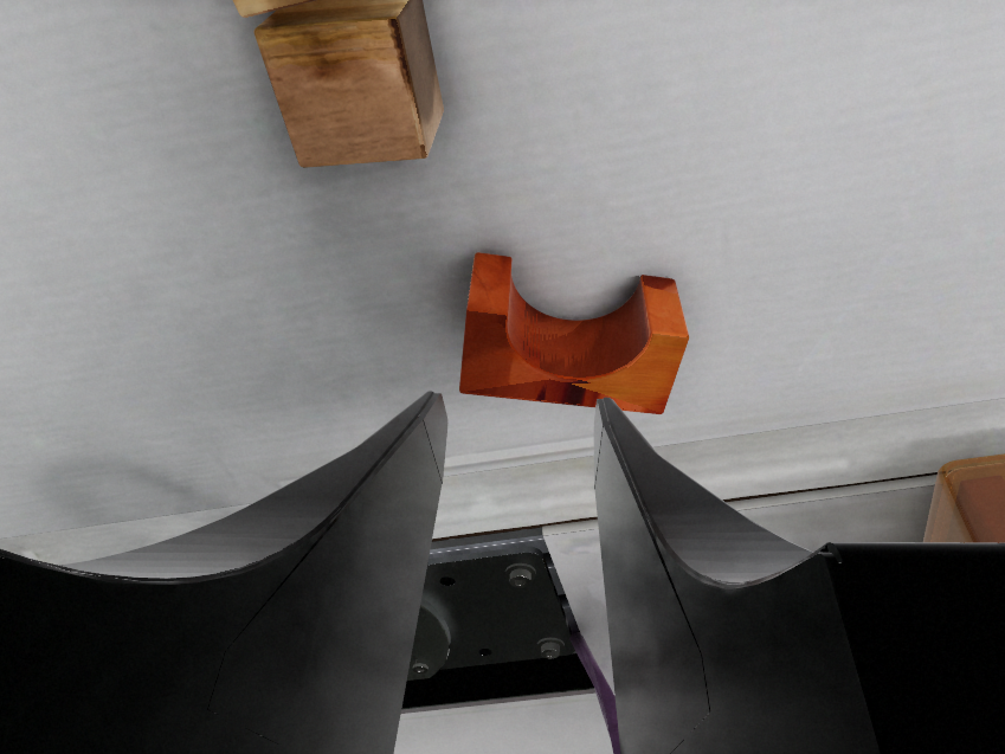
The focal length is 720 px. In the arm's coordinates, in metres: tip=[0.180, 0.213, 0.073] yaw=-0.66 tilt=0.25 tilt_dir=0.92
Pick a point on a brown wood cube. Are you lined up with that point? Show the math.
Brown wood cube: pixel (366, 92)
Going straight down, the gripper lands at: (529, 215)
Gap right in the picture ≈ -0.032 m
Gap up in the picture ≈ 0.043 m
Picture right, in the arm's axes = (cos(yaw), sin(yaw)) = (cos(-0.66), sin(-0.66)) = (0.790, -0.613)
Picture up, in the arm's axes = (-sin(yaw), cos(yaw)) = (0.613, 0.790)
Move = gap right * picture right + gap up * picture up = -0.032 * (0.790, -0.613) + 0.043 * (0.613, 0.790) = (0.001, 0.054) m
New position = tip + move = (0.180, 0.213) + (0.001, 0.054) = (0.181, 0.267) m
Length of the move = sqrt(0.001^2 + 0.054^2) = 0.054 m
Lined up (within 0.02 m)? 0.054 >= 0.02, so no
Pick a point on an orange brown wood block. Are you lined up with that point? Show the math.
Orange brown wood block: pixel (504, 363)
Going straight down, the gripper lands at: (529, 215)
Gap right in the picture ≈ -0.006 m
Gap up in the picture ≈ -0.028 m
Picture right, in the arm's axes = (cos(yaw), sin(yaw)) = (cos(-0.66), sin(-0.66)) = (0.790, -0.613)
Picture up, in the arm's axes = (-sin(yaw), cos(yaw)) = (0.613, 0.790)
Move = gap right * picture right + gap up * picture up = -0.006 * (0.790, -0.613) + (-0.028) * (0.613, 0.790) = (-0.022, -0.018) m
New position = tip + move = (0.180, 0.213) + (-0.022, -0.018) = (0.158, 0.195) m
Length of the move = sqrt((-0.022)^2 + (-0.018)^2) = 0.028 m
Lined up (within 0.02 m)? 0.028 >= 0.02, so no
